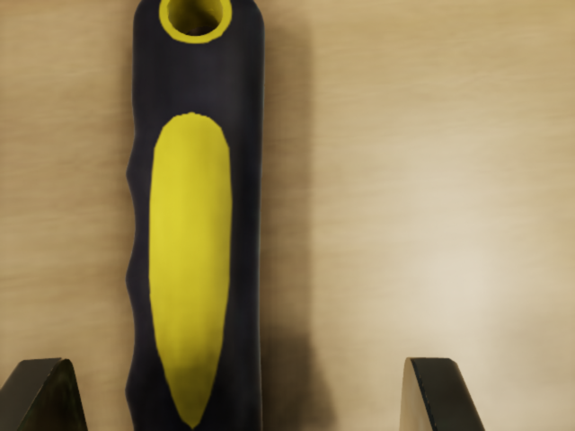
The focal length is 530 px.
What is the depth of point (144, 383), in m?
0.093
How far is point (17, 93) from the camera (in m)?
0.119
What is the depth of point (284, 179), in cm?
11.9
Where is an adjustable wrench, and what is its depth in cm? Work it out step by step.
Position in the image: (181, 112)
Opposite edges: (134, 215), (260, 216)
Size in pixels = √((260 - 134)² + (216 - 215)²) = 126 px
Actual size ≈ 2.3 cm
Distance from the camera = focal length · actual size / size in pixels = 530 · 2.3 / 126 = 9.7 cm
